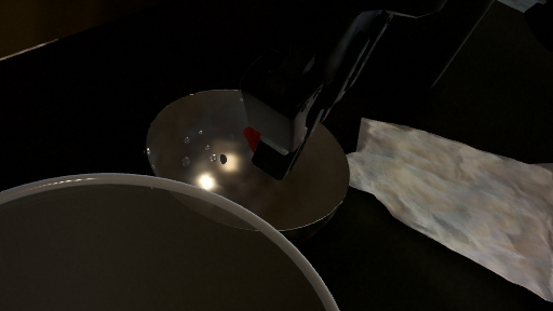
1. the depth at pixel (x=203, y=97), in cm? No need to be exact.
37 cm
2. the depth at pixel (x=481, y=198), in cm? No need to be exact.
43 cm
3. the depth at pixel (x=361, y=119), in cm? No need to be exact.
48 cm
4. the depth at pixel (x=431, y=149), in cm? No need to be exact.
47 cm
5. the depth at pixel (x=298, y=178), in cm? No need to be exact.
38 cm
6. the depth at pixel (x=4, y=177), in cm? No need to be exact.
35 cm
7. Please report the distance between the lens and pixel (x=433, y=262). In cm, please. No need to be exact.
38 cm
